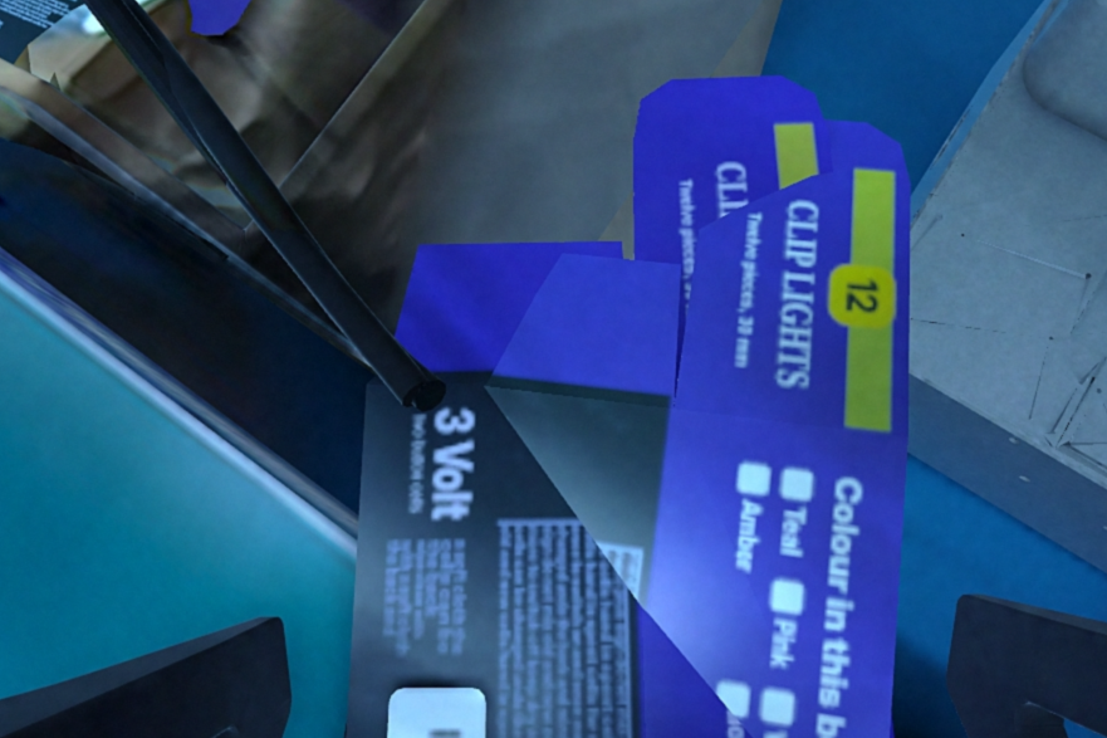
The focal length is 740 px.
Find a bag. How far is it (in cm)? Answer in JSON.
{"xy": [223, 130], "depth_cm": 8.7}
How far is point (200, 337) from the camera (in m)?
0.942
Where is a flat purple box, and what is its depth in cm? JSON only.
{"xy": [789, 477], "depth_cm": 10.8}
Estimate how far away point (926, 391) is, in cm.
63.1
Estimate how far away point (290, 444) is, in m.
0.905
